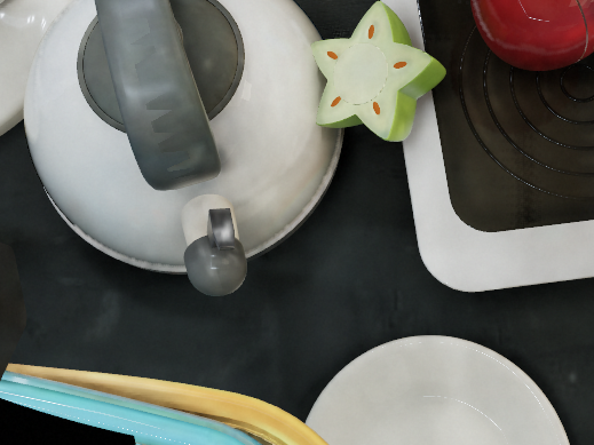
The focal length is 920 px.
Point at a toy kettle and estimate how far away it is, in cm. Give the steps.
Position in the image: (187, 199)
Edges: (48, 27), (319, 202)
Size in pixels = √((319 − 48)² + (202 − 27)²) = 323 px
Physical size ≈ 11.8 cm
Depth = focal length × physical size / size in pixels = 920 × 11.8 / 323 = 33.6 cm
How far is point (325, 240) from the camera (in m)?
0.365
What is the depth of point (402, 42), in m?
0.328
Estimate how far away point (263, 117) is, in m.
0.315
